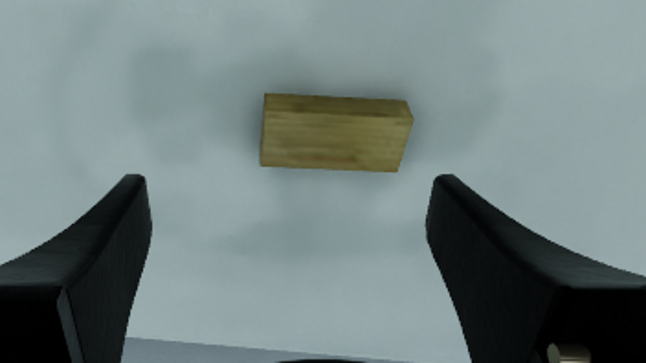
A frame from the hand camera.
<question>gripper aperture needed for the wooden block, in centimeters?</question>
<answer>Around 3.1 cm</answer>
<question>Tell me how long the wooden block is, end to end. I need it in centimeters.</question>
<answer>Around 6.1 cm</answer>
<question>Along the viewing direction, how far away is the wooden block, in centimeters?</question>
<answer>Around 22.2 cm</answer>
